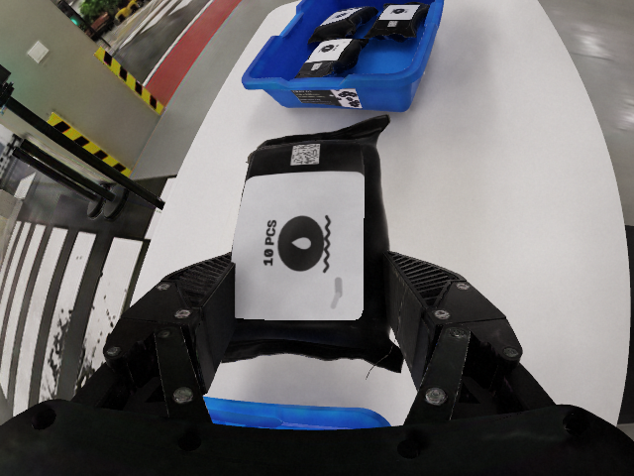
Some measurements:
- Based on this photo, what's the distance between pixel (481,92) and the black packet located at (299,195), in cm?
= 31.7
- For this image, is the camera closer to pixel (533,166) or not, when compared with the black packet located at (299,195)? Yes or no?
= no
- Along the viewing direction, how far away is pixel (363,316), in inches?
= 4.8
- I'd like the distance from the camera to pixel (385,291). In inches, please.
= 5.2
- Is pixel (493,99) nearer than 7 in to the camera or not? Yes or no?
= no
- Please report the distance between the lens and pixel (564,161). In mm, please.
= 244
